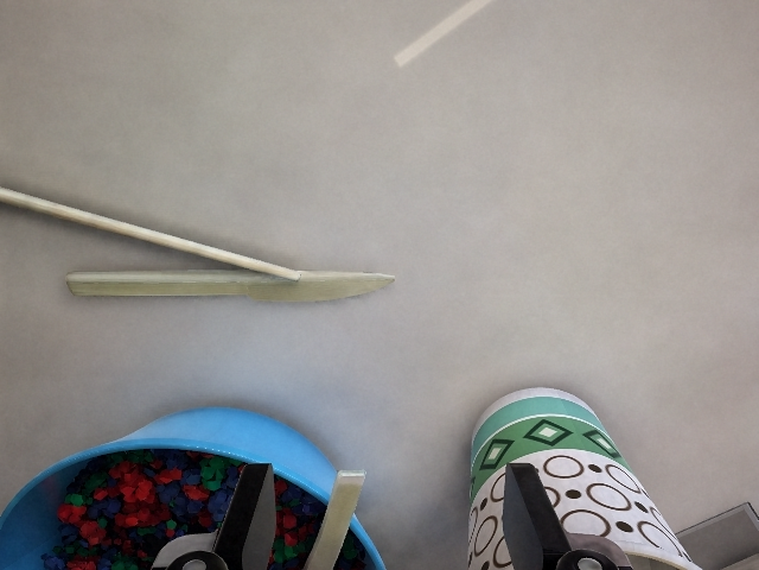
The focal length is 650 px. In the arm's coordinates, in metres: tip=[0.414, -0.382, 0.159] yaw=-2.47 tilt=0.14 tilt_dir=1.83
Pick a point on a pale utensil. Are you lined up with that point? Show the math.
Pale utensil: pixel (104, 282)
Spot straight below the gripper: (399, 302)
Error right in the image ≈ -0.131 m
Error up in the image ≈ 0.008 m
Image right, in the arm's axes = (cos(yaw), sin(yaw)) = (cos(-2.47), sin(-2.47)) = (-0.783, -0.622)
Image up, in the arm's axes = (-sin(yaw), cos(yaw)) = (0.622, -0.783)
Move = error right · image right + error up · image up = -0.131 · (-0.783, -0.622) + 0.008 · (0.622, -0.783) = (0.108, 0.075) m
New position = tip + move = (0.414, -0.382) + (0.108, 0.075) = (0.522, -0.307) m
Distance to move = √(0.108² + 0.075²) = 0.131 m
Lined up (within 0.02 m)? 0.131 ≥ 0.02, so no
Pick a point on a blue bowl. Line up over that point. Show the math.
Blue bowl: pixel (31, 506)
Spot straight below the gripper: (399, 302)
Error right in the image ≈ -0.155 m
Error up in the image ≈ -0.075 m
Image right, in the arm's axes = (cos(yaw), sin(yaw)) = (cos(-2.47), sin(-2.47)) = (-0.783, -0.622)
Image up, in the arm's axes = (-sin(yaw), cos(yaw)) = (0.622, -0.783)
Move = error right · image right + error up · image up = -0.155 · (-0.783, -0.622) + (-0.075) · (0.622, -0.783) = (0.075, 0.155) m
New position = tip + move = (0.414, -0.382) + (0.075, 0.155) = (0.489, -0.227) m
Distance to move = √(0.075² + 0.155²) = 0.172 m
Already lined up (within 0.02 m)? 0.172 ≥ 0.02, so no
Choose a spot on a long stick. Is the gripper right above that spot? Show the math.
Long stick: pixel (114, 226)
Spot straight below the gripper: (399, 302)
Error right in the image ≈ -0.121 m
Error up in the image ≈ 0.035 m
Image right, in the arm's axes = (cos(yaw), sin(yaw)) = (cos(-2.47), sin(-2.47)) = (-0.783, -0.622)
Image up, in the arm's axes = (-sin(yaw), cos(yaw)) = (0.622, -0.783)
Move = error right · image right + error up · image up = -0.121 · (-0.783, -0.622) + 0.035 · (0.622, -0.783) = (0.117, 0.048) m
New position = tip + move = (0.414, -0.382) + (0.117, 0.048) = (0.531, -0.334) m
Distance to move = √(0.117² + 0.048²) = 0.126 m
Lined up (within 0.02 m)? 0.126 ≥ 0.02, so no
